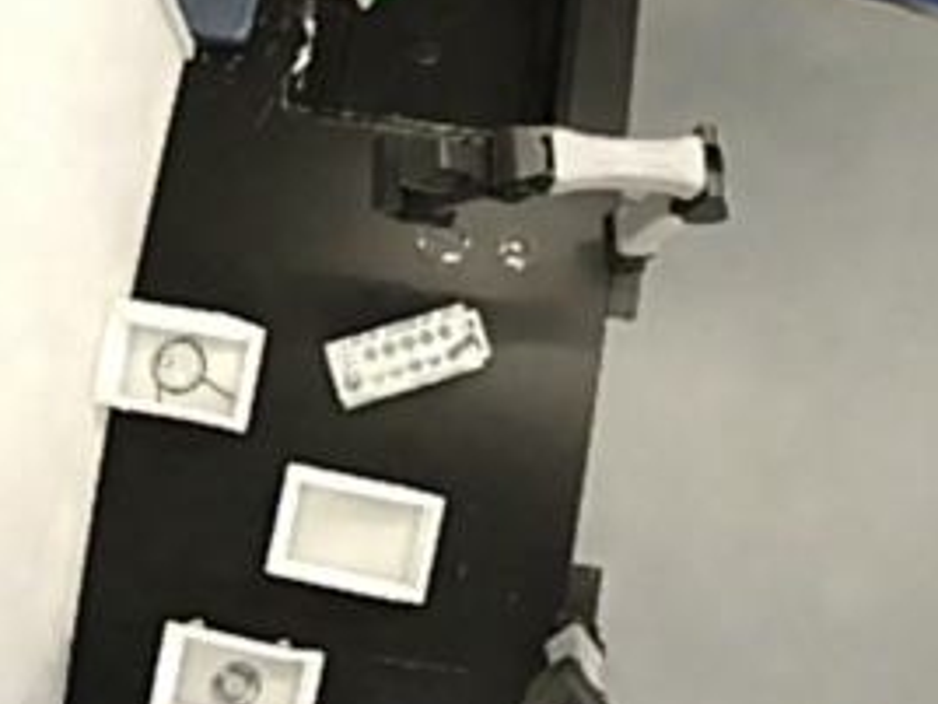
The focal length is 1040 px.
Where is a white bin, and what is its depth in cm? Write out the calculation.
Position in the image: (390, 558)
Edge pixels: (280, 518), (433, 550)
Apparent size = √((433 - 280)² + (550 - 518)²) = 156 px
True size ≈ 23.0 cm
Distance = focal length · true size / apparent size = 1040 · 23.0 / 156 = 153.3 cm
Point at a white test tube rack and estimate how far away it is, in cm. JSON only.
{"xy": [407, 341], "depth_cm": 155.8}
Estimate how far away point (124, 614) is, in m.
1.546
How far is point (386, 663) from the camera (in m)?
1.543
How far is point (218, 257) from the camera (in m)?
1.572
